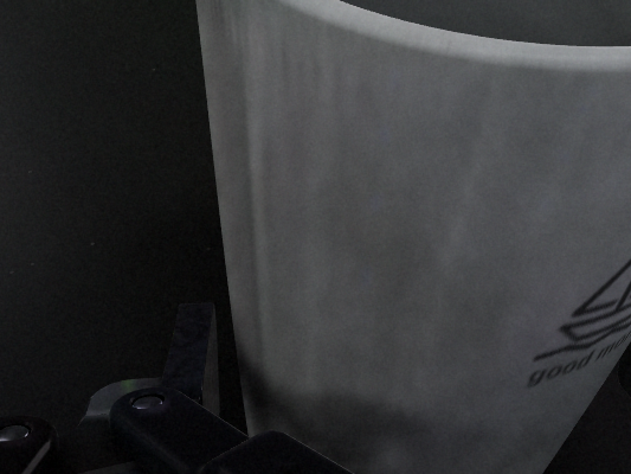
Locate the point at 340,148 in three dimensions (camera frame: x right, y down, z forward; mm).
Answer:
(3, -10, 87)

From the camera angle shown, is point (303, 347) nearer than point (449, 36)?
No

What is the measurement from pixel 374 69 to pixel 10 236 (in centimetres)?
18.1

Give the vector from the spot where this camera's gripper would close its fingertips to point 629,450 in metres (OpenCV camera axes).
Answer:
(0.054, 0.034, 0.013)

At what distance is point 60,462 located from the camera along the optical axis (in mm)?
106

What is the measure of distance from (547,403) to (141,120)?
19.7cm

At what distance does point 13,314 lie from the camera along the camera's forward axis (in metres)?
0.21

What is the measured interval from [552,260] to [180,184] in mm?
175

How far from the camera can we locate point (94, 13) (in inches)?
13.07

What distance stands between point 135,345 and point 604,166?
0.15 metres

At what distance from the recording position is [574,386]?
120 mm

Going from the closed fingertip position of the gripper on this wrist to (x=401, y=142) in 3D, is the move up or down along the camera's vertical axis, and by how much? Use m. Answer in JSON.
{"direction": "up", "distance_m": 0.027}

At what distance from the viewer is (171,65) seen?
30.3 centimetres

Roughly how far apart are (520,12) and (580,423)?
0.10m

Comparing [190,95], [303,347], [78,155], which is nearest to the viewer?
[303,347]

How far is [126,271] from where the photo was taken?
220 mm

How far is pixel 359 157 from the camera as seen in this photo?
0.282ft

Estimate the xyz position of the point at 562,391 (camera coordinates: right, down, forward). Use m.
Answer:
(0.038, 0.024, 0.119)

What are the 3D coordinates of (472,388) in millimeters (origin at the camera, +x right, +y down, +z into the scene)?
(23, 22, 112)

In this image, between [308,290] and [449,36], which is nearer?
[449,36]

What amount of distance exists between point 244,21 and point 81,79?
0.742ft

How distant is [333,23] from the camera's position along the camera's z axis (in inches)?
3.00

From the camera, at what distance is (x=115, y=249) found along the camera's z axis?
22.7 centimetres

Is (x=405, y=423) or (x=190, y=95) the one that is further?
(x=190, y=95)

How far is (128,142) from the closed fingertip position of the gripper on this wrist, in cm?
13.7

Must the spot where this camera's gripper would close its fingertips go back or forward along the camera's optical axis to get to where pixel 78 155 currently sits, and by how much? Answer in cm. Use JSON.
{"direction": "forward", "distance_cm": 8.6}

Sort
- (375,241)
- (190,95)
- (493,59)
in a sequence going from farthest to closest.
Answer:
(190,95) > (375,241) > (493,59)
